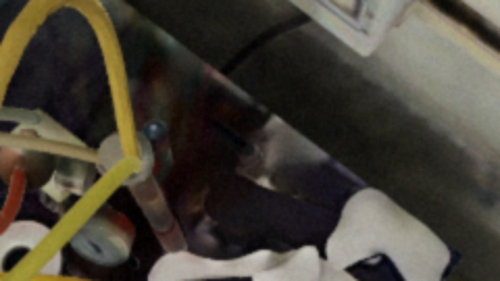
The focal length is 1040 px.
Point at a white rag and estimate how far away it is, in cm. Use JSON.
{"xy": [423, 271], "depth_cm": 110.0}
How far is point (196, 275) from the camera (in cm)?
108.8
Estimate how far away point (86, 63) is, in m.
1.204
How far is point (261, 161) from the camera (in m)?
1.155
